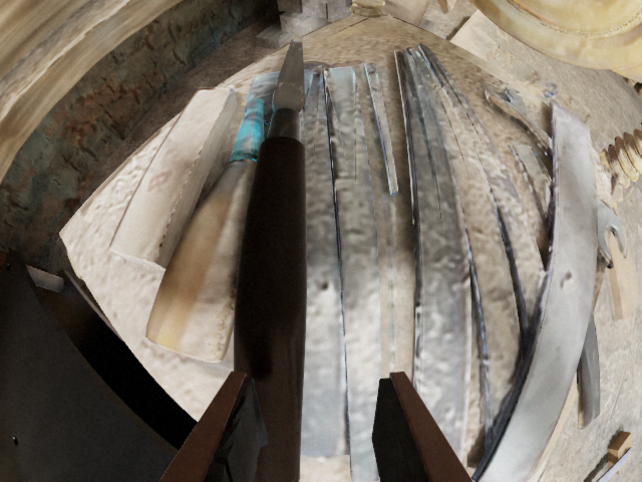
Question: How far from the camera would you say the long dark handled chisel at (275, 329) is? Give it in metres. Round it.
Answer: 0.10 m

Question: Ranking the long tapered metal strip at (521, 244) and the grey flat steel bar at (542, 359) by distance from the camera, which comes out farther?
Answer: the long tapered metal strip

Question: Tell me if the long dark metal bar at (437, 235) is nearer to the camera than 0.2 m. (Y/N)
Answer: Y

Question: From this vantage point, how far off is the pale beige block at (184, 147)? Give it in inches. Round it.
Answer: 6 in

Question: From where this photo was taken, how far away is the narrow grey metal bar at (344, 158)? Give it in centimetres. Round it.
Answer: 16 cm

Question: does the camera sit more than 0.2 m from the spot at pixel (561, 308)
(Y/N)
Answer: N

